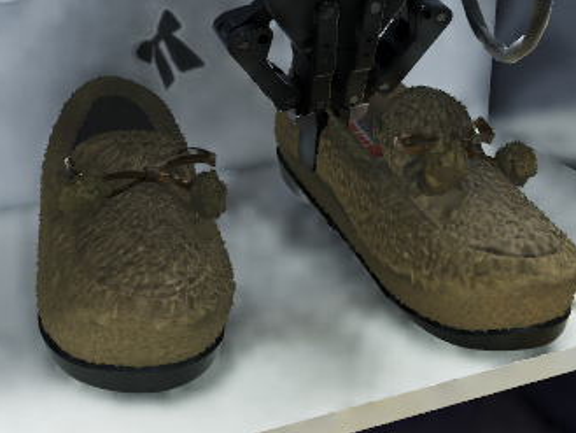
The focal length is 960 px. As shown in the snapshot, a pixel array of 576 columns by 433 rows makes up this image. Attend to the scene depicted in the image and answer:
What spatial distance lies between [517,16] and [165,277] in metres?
0.390

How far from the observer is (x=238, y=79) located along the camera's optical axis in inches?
25.87

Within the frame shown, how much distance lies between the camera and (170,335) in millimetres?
406

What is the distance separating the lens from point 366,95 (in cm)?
53.4

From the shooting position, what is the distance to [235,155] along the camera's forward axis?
2.223ft

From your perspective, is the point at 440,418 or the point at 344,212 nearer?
the point at 344,212

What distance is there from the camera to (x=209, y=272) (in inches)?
17.39

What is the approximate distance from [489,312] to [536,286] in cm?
2.5

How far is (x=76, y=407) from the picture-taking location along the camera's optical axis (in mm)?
425

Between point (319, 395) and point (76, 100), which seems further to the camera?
point (76, 100)

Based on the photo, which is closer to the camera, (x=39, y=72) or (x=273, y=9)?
(x=273, y=9)

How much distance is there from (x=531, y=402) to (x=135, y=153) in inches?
16.88

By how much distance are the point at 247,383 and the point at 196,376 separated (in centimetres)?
2.4

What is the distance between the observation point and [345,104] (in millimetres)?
526

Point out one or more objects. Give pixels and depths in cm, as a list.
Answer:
- brown fuzzy shoe (415, 153): 47.4 cm

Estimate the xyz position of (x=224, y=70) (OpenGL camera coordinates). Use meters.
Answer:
(-0.043, 0.098, -0.650)

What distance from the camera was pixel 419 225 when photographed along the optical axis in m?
0.466

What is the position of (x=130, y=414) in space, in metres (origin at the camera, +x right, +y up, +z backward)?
(-0.069, -0.087, -0.420)
